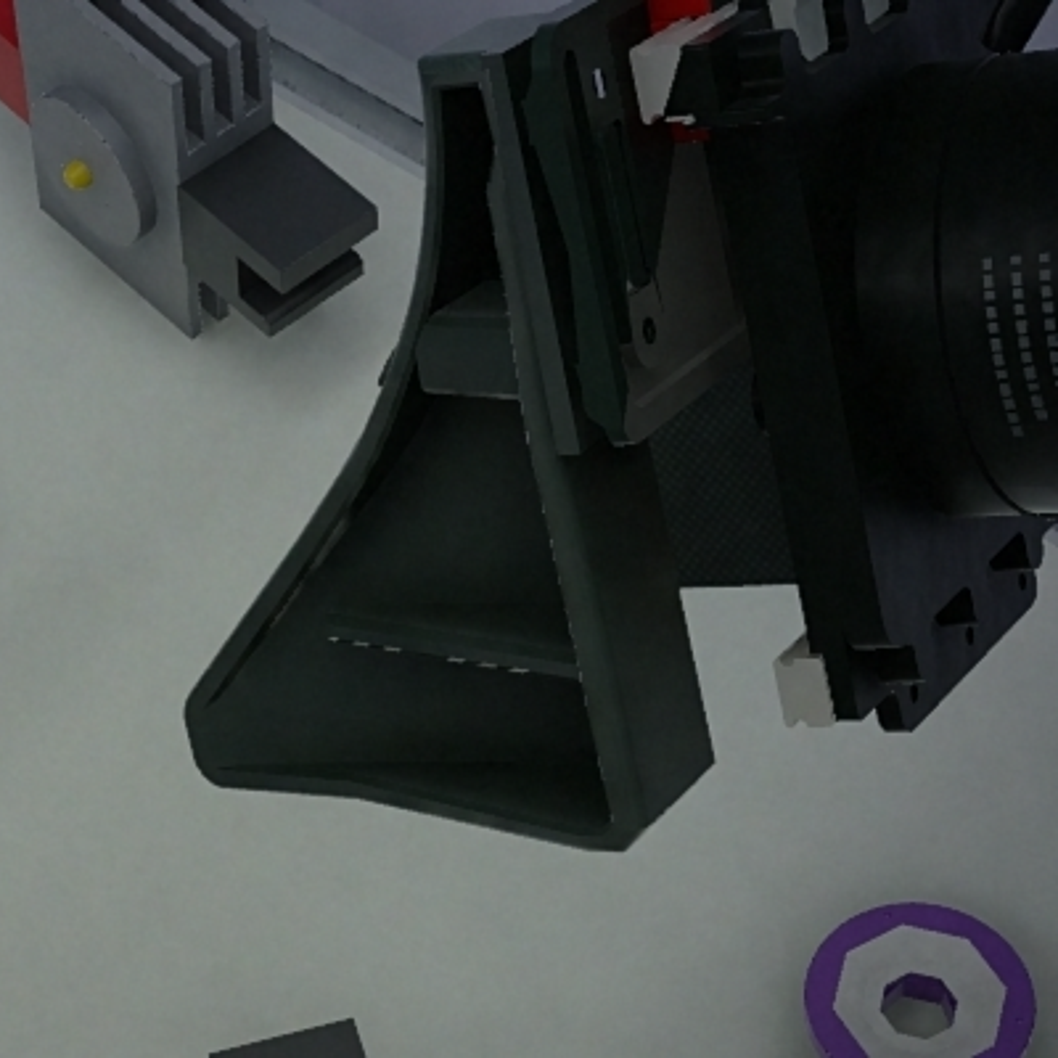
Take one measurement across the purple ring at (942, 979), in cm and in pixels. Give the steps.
Actual size ~ 4.1 cm
Edge pixels: (804, 979), (1030, 979)
Size in the image = 1030 - 804 = 226 px
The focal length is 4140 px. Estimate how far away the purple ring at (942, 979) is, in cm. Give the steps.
Depth = focal length * actual size / size in the image = 4140 * 4.1 / 226 = 75.1 cm
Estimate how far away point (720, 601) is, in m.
0.831
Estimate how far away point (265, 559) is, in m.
0.843
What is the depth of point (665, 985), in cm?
77.7
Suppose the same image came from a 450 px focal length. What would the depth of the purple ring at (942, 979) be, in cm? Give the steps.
Depth = focal length * actual size / size in the image = 450 * 4.1 / 226 = 8.2 cm
